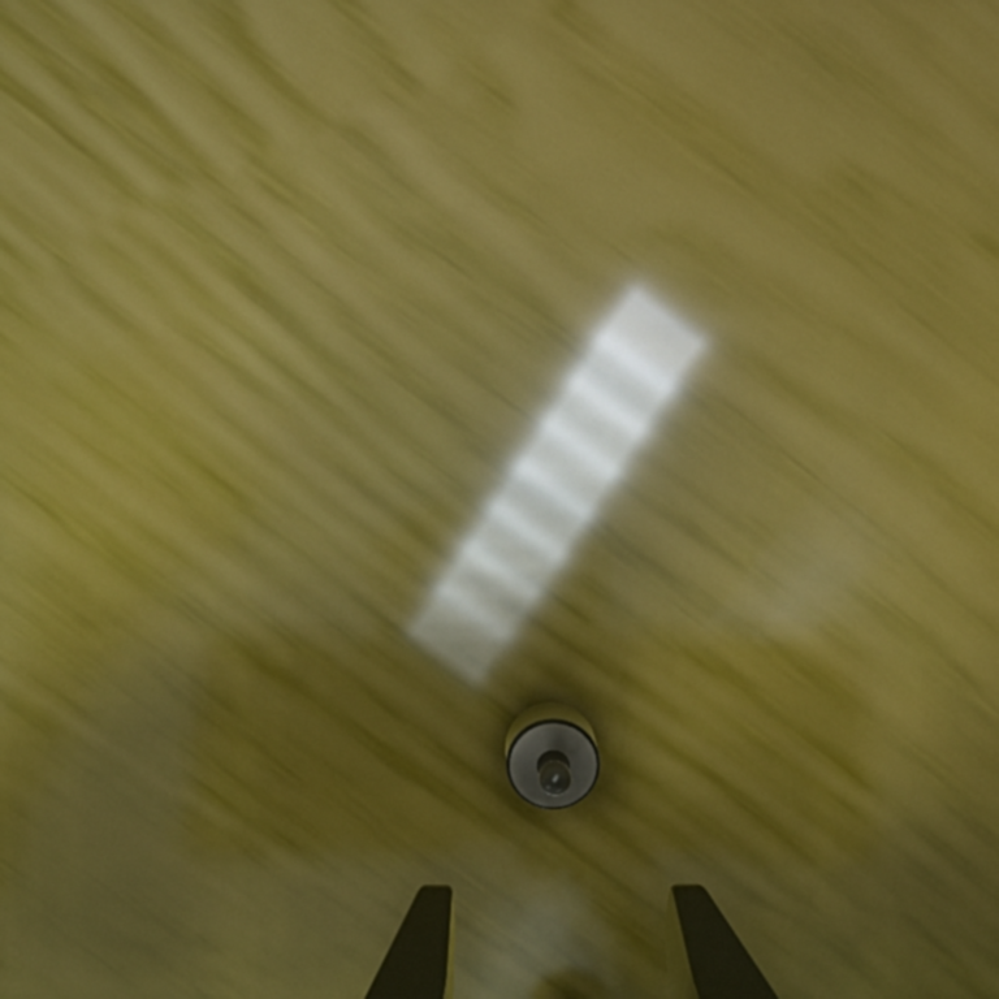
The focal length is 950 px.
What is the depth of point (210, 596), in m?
0.15
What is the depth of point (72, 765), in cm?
15.5
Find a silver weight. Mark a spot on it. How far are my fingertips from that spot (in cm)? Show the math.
Where the fingertips would meet: pixel (559, 908), depth: about 12.0 cm
Silver weight: pixel (544, 773), depth: about 14.0 cm
Ahead = object depth - fingertip depth = 14.0 - 12.0 = 2.0 cm
Right of the fingertips: about -0.1 cm
Down from the fingertips: about -1.2 cm
Total distance = sqrt(ahead^2 + right^2 + down^2) = sqrt(2.0^2 + (-0.1)^2 + (-1.2)^2) = 2.3 cm
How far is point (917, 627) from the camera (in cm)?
15.2
